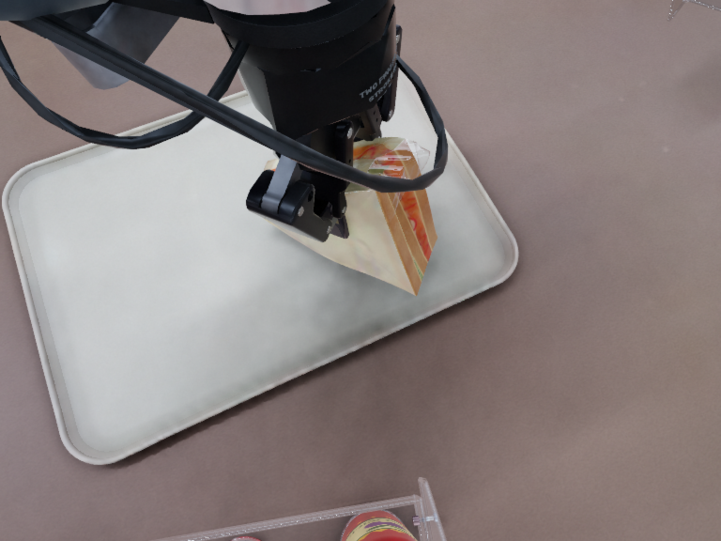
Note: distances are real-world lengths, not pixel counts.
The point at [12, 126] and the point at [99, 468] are 12.6 inches apart.
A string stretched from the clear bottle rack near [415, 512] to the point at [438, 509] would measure 0.7 inches.
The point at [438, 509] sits 13.8 inches from the camera.
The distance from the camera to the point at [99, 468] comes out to 13.9 inches.
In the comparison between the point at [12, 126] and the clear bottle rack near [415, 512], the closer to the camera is the clear bottle rack near [415, 512].
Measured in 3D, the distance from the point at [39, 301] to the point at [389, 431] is 11.5 inches.
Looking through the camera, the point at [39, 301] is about 15.2 inches away.
